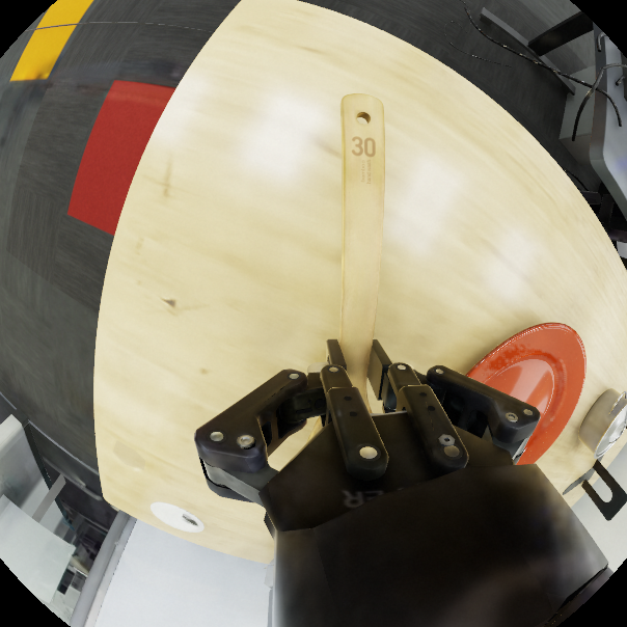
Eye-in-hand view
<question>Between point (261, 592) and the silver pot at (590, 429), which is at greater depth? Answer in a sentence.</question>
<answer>As for point (261, 592) and the silver pot at (590, 429), the farther away is point (261, 592).</answer>
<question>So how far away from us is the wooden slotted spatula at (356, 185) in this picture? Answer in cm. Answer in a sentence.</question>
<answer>The wooden slotted spatula at (356, 185) is at a depth of 13.0 centimeters.</answer>
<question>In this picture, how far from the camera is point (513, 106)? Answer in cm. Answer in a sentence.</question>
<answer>Point (513, 106) appears at a camera distance of 68.5 centimeters.</answer>
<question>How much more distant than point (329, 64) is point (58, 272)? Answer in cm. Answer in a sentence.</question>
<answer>The depth gap between point (329, 64) and the farther point (58, 272) is 73.3 centimeters.</answer>
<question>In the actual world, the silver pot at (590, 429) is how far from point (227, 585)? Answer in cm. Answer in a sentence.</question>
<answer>The 3D distance between the silver pot at (590, 429) and point (227, 585) comes to 81.8 centimeters.</answer>
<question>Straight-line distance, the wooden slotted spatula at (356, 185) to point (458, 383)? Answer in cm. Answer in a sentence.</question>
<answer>distance from the wooden slotted spatula at (356, 185) to point (458, 383) is roughly 10.8 centimeters</answer>
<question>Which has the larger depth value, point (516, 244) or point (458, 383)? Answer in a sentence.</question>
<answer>Of point (516, 244) and point (458, 383), the one sitting further away is point (516, 244).</answer>
